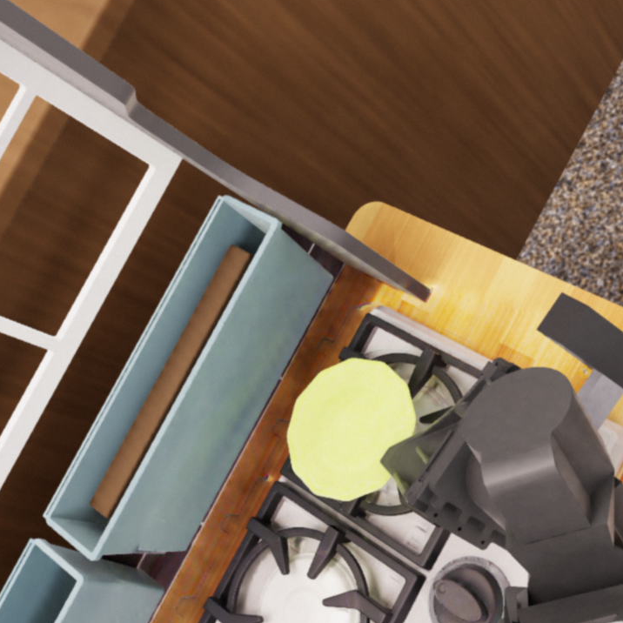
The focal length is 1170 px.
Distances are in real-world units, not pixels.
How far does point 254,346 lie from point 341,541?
5.89 inches

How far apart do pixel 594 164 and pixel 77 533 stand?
34.50 inches

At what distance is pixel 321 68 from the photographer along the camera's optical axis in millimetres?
1024

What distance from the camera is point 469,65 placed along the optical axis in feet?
3.91

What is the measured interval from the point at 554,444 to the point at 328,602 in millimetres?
318

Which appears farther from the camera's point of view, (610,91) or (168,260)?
(610,91)

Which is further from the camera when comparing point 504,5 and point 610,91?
point 610,91

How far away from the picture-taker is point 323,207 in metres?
1.11

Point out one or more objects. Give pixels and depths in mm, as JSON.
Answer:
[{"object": "yellow green plate", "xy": [326, 449], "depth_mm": 800}]

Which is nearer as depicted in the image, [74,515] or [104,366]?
[74,515]

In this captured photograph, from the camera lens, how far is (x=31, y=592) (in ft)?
2.60

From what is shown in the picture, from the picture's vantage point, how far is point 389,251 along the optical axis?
90.0 cm

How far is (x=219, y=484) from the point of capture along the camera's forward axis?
0.86 metres

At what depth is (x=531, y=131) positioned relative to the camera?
1338 millimetres

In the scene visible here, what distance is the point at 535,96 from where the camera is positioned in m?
1.31

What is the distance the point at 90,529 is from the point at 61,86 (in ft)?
1.01

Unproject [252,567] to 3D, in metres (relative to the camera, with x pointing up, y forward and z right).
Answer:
(-0.187, 0.869, -0.043)

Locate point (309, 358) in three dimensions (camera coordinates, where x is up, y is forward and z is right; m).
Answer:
(-0.036, 0.909, -0.002)
